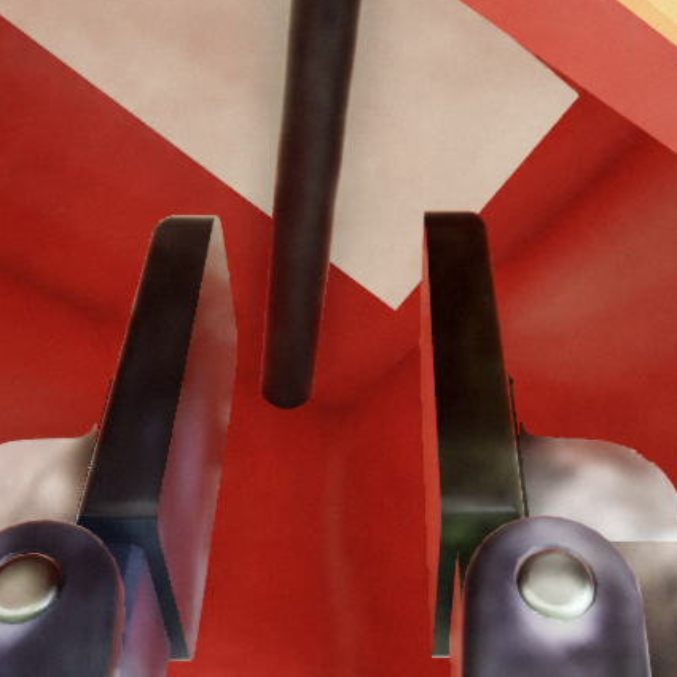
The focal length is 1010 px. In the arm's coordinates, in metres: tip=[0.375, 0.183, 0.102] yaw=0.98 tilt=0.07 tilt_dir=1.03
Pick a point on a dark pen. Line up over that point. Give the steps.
Dark pen: pixel (313, 59)
Spot straight below the gripper: (318, 92)
Gap right in the picture ≈ -0.001 m
Gap up in the picture ≈ 0.005 m
Picture right, in the arm's axes = (cos(yaw), sin(yaw)) = (cos(0.98), sin(0.98)) = (0.557, 0.830)
Picture up, in the arm's axes = (-sin(yaw), cos(yaw)) = (-0.830, 0.557)
Move = gap right × picture right + gap up × picture up = -0.001 × (0.557, 0.830) + 0.005 × (-0.830, 0.557) = (-0.005, 0.002) m
Target = tip + move = (0.375, 0.183) + (-0.005, 0.002) = (0.370, 0.185) m
Length of the move = √((-0.005)² + 0.002²) = 0.005 m
Lined up before moving (within 0.02 m)? 0.005 < 0.02, so yes
